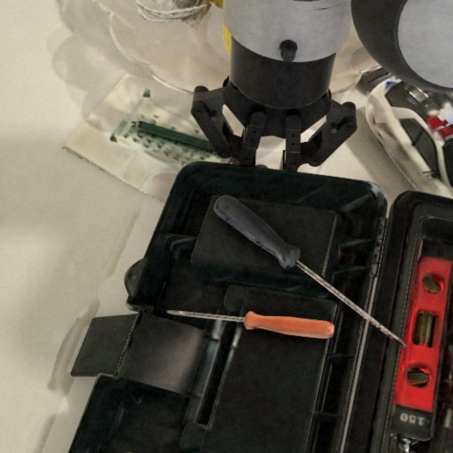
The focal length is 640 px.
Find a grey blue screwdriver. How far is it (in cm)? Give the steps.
Position in the image: (228, 210)
Edges: (217, 199), (400, 345)
Span in the image = √((400 − 217)² + (345 − 199)²) = 234 px
Actual span ≈ 17.5 cm
Depth = focal length × actual span / span in the image = 640 × 17.5 / 234 = 47.9 cm
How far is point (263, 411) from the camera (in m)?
0.431
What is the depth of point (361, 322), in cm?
44.4
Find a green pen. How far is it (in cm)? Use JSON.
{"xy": [158, 129], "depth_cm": 59.7}
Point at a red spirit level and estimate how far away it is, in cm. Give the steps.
Position in the image: (426, 364)
Edges: (411, 437), (437, 242)
Span in the image = √((437 − 411)² + (437 − 242)²) = 197 px
Actual span ≈ 14.4 cm
Depth = focal length × actual span / span in the image = 640 × 14.4 / 197 = 46.8 cm
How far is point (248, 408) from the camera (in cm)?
43.3
